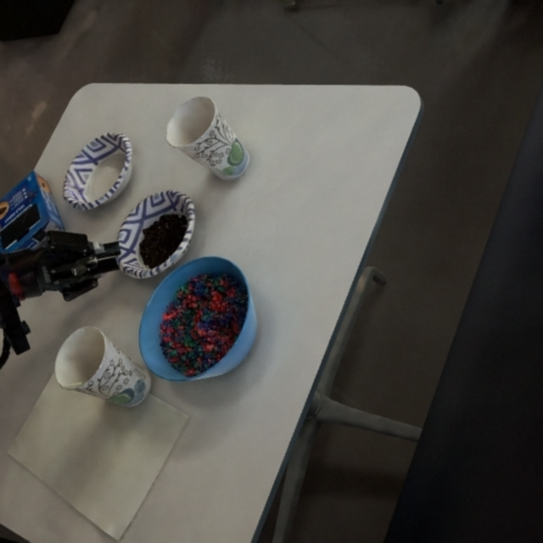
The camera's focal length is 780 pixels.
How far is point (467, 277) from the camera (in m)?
1.773
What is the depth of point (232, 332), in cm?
101.8
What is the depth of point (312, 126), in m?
1.152
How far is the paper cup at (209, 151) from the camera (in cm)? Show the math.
True size ≈ 13.2 cm
Opposite edges: (180, 106), (229, 180)
Size in the image = √((229 − 180)² + (180 − 106)²) = 89 px
Depth = focal length × true size / size in the image = 780 × 13.2 / 89 = 115.7 cm
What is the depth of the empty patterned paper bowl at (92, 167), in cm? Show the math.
True size ≈ 14.8 cm
Opposite edges: (68, 204), (130, 142)
Size in the image = √((130 − 68)² + (204 − 142)²) = 88 px
Depth = focal length × true size / size in the image = 780 × 14.8 / 88 = 131.2 cm
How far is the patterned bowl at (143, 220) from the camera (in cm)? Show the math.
True size ≈ 15.0 cm
Opposite edges: (120, 269), (190, 199)
Size in the image = √((190 − 120)² + (269 − 199)²) = 99 px
Depth = focal length × true size / size in the image = 780 × 15.0 / 99 = 118.2 cm
